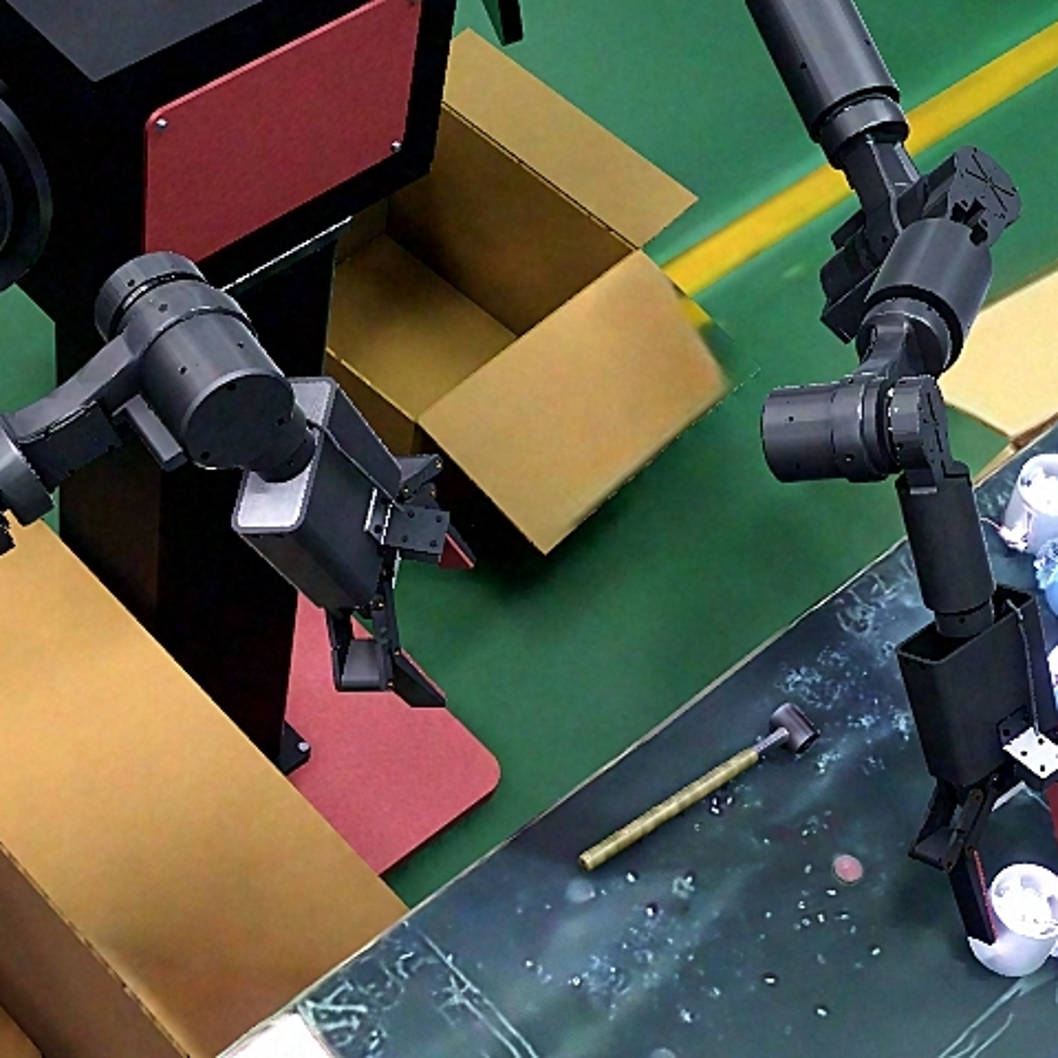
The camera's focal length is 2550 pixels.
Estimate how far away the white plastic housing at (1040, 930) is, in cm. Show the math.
Actual size ≈ 6.9 cm
Endpoints: (1037, 969), (1046, 868)
Apparent size = √((1046 − 1037)² + (969 − 868)²) = 101 px
Depth = focal length × actual size ÷ apparent size = 2550 × 6.9 ÷ 101 = 174.2 cm
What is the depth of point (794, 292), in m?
3.053
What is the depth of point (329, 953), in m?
2.004
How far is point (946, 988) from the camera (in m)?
1.707
